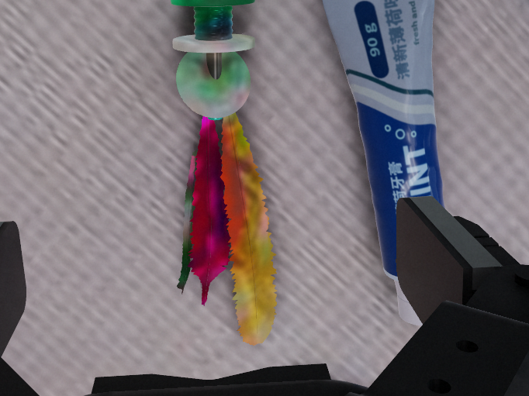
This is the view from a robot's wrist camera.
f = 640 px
Robot, how far forward along the approach axis is the feather shuttlecock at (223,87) from your fingertips?
a) 6.5 inches
b) 4.4 inches
a
What's the left-right, up-down, front-back correction to get the jaws on the toothpaste tube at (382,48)?
a) 3.4 inches to the left, then 0.9 inches down, then 6.4 inches forward
b) 3.4 inches to the right, then 0.9 inches up, then 6.4 inches forward
c) 3.4 inches to the right, then 0.9 inches down, then 6.4 inches forward
d) 3.4 inches to the left, then 0.9 inches up, then 6.4 inches forward
b
Along the gripper's pointing direction, would point (279,359) lie beyond a 3 inches advance?
a) No
b) Yes
b
whats the distance to point (149,352) from the gripper fingers
a) 6.5 inches
b) 9.7 inches
c) 14.5 inches
b
how far is point (1,56) away from the gripper tips
a) 8.5 inches
b) 14.5 inches
a
